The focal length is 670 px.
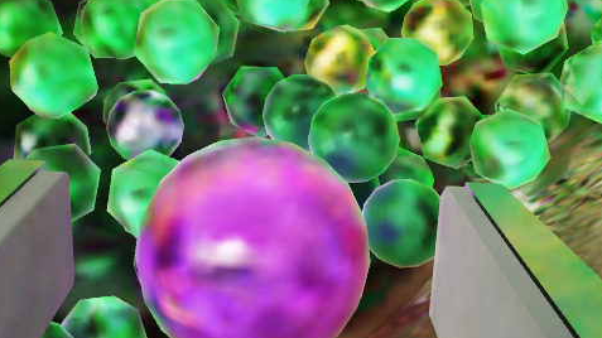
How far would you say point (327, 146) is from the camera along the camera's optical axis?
9.7cm

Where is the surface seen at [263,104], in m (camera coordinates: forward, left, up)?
(0.120, 0.007, 0.012)

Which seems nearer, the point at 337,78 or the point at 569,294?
the point at 569,294

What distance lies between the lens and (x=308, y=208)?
7.5cm

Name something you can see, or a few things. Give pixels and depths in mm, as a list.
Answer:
- purple bead [290, 283]: 73 mm

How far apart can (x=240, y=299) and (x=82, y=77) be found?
51 millimetres

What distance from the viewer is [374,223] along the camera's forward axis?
101 millimetres

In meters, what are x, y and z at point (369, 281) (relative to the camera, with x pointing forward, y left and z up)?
(0.117, -0.012, -0.020)

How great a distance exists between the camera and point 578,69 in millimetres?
115

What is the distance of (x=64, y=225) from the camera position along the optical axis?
7.3cm

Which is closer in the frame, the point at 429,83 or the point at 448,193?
the point at 448,193

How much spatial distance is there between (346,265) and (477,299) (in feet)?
0.06

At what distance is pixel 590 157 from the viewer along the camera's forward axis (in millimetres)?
128

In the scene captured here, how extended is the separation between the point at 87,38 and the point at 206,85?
2.6 cm

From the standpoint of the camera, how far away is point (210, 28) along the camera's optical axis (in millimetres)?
103

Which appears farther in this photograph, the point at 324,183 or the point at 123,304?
the point at 123,304

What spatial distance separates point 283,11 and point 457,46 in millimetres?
38

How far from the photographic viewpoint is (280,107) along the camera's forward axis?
0.11 meters
